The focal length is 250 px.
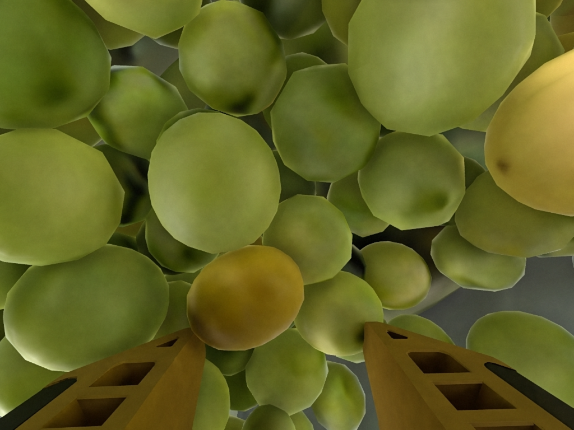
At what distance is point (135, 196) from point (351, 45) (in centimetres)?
8.9

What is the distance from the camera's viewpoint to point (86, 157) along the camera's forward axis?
6.7 cm

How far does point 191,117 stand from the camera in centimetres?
6.2

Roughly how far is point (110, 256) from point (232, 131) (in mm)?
62

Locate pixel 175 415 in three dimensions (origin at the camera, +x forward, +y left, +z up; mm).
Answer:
(64, 29, -52)

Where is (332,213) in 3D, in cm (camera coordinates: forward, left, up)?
(8.5, -1.6, 0.1)

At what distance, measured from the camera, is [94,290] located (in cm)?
7.3

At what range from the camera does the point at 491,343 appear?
0.097 meters

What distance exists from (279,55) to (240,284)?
0.072 metres

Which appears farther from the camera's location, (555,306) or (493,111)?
(555,306)

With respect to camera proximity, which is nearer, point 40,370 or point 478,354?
point 478,354

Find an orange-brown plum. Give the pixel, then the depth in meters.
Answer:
[236,300], 0.065 meters

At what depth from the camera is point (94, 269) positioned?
76 mm

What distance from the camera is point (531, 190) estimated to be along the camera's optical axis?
0.199 feet

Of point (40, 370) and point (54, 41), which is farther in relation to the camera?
point (40, 370)

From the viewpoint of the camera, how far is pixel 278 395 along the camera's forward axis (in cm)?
10.6

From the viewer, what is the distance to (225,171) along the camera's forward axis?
0.184 feet

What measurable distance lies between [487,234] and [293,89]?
3.36 inches
